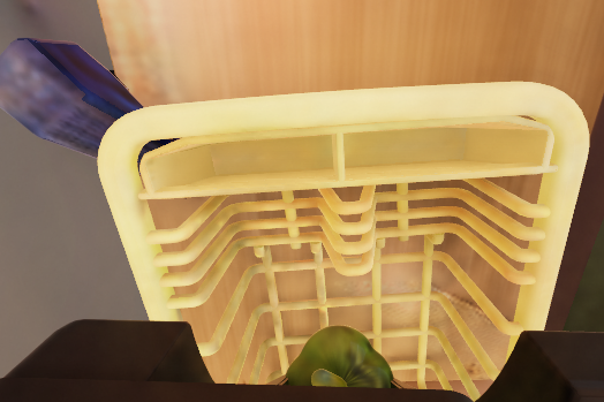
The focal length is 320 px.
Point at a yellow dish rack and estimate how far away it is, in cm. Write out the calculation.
Pixel: (557, 141)
Endpoints: (128, 258), (566, 238)
Span in pixels = sqrt((566 - 128)**2 + (258 - 238)**2) = 438 px
True span ~ 12.9 cm
Depth = focal length * true span / span in pixels = 320 * 12.9 / 438 = 9.4 cm
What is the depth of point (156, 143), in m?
0.111
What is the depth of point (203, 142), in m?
0.083
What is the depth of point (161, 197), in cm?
8.9
